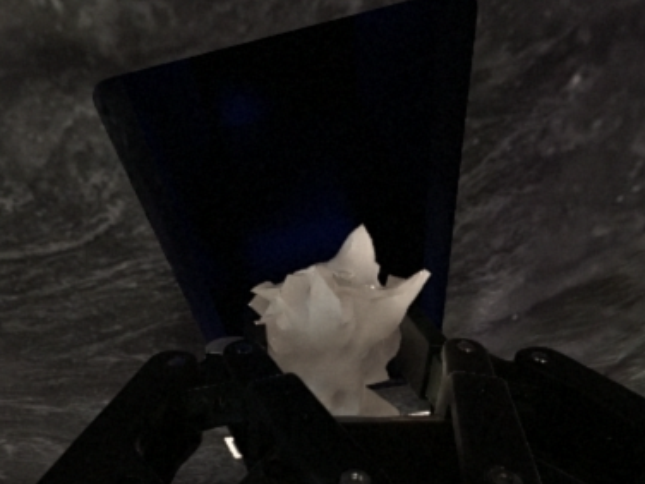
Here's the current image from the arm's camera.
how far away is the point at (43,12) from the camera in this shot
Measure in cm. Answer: about 13.7cm
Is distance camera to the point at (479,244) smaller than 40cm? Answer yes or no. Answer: yes
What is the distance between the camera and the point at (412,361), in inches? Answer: about 5.7in
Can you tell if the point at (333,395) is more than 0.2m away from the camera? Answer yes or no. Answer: no
